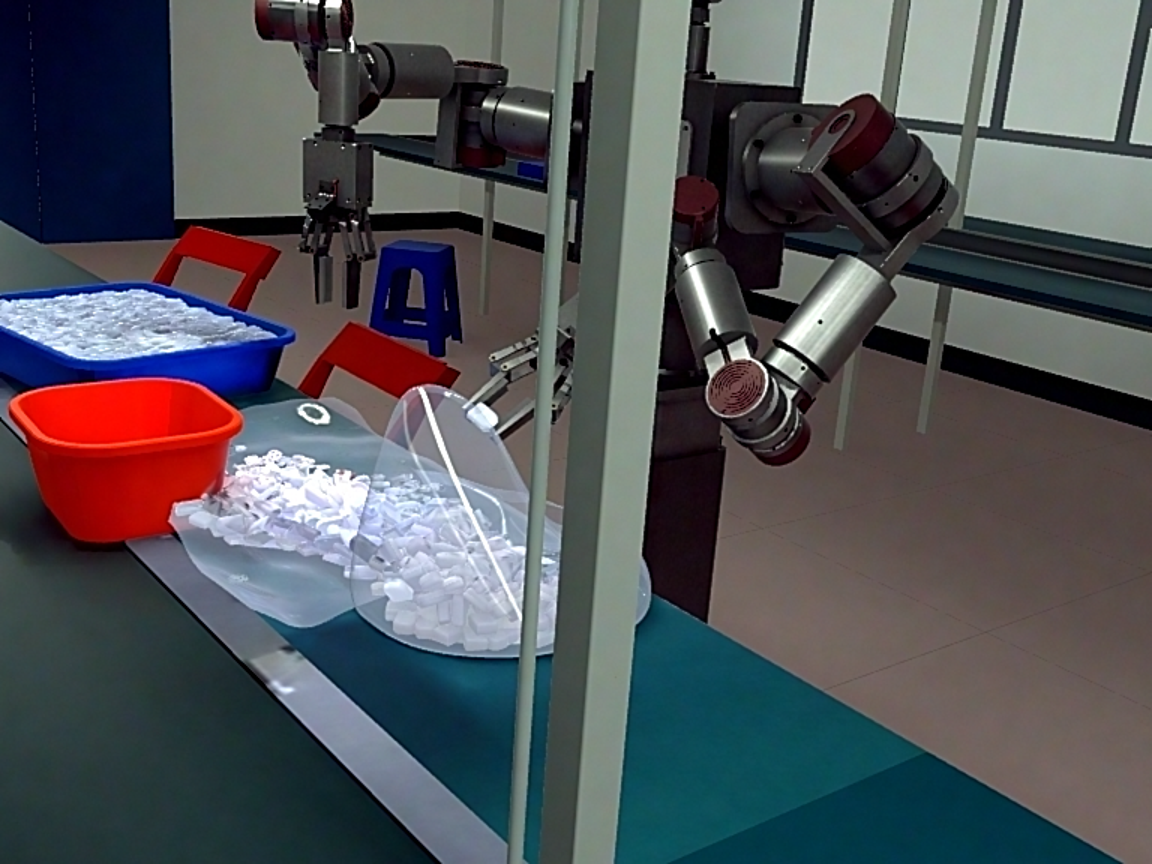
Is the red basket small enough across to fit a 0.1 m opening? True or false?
false
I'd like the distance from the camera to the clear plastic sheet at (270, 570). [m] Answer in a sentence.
From the viewpoint of this photo, the clear plastic sheet at (270, 570) is 1.38 m away.
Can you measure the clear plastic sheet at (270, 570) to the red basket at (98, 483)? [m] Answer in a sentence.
The 3D distance between the clear plastic sheet at (270, 570) and the red basket at (98, 483) comes to 0.21 m.
